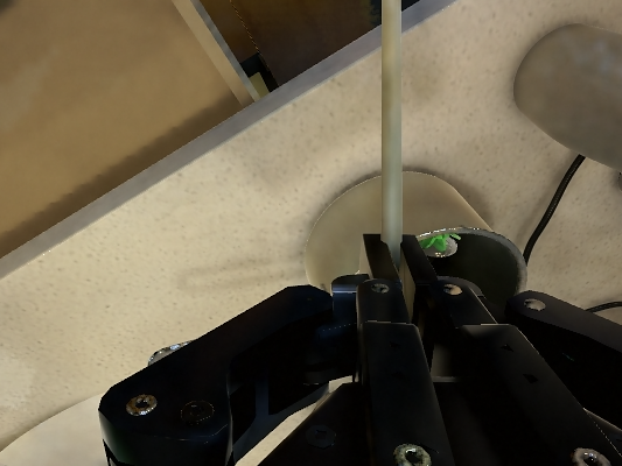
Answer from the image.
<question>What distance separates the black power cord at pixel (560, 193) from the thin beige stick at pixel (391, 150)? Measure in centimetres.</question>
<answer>37.6 centimetres</answer>
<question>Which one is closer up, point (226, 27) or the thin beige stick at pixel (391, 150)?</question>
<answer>the thin beige stick at pixel (391, 150)</answer>
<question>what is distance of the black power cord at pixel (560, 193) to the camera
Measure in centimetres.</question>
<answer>46.9 centimetres</answer>
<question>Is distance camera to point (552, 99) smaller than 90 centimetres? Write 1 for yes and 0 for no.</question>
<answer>1</answer>
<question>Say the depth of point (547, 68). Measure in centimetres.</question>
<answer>36.9 centimetres</answer>
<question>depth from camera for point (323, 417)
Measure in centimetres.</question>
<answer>8.5 centimetres</answer>
